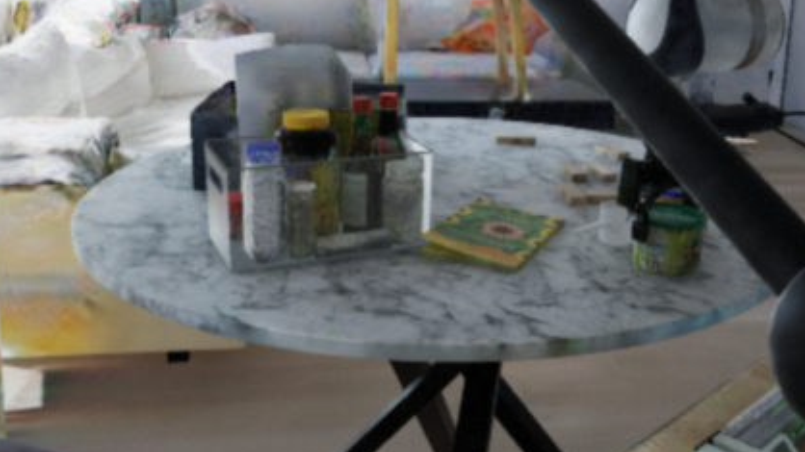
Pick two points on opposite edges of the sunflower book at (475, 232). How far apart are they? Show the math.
Physical span: about 14.2 cm
Opposite edges: (435, 225), (544, 244)
Span in pixels = sqrt((544 - 435)^2 + (244 - 225)^2) = 111 px
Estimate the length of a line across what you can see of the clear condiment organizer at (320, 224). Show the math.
Physical span: about 26.7 cm
Opposite edges: (208, 206), (431, 193)
Span in pixels = sqrt((431 - 208)^2 + (206 - 193)^2) = 223 px
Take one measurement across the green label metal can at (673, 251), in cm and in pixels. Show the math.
Physical span: about 8.3 cm
Opposite edges: (633, 251), (702, 251)
Span in pixels = 702 - 633 = 69 px
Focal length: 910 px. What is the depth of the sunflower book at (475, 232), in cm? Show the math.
Depth = focal length * physical span / span in pixels = 910 * 14.2 / 111 = 116.4 cm
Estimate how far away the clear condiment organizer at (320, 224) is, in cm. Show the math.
Depth = focal length * physical span / span in pixels = 910 * 26.7 / 223 = 109.0 cm
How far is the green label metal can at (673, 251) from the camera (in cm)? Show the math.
Depth = focal length * physical span / span in pixels = 910 * 8.3 / 69 = 109.5 cm
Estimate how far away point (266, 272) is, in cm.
105.3
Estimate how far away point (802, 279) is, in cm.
25.3
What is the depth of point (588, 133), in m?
1.823
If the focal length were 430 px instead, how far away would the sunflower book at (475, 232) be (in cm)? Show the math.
Depth = focal length * physical span / span in pixels = 430 * 14.2 / 111 = 55.0 cm
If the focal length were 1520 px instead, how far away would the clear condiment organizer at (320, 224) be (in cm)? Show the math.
Depth = focal length * physical span / span in pixels = 1520 * 26.7 / 223 = 182.0 cm
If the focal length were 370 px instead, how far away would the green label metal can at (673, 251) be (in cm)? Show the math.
Depth = focal length * physical span / span in pixels = 370 * 8.3 / 69 = 44.5 cm
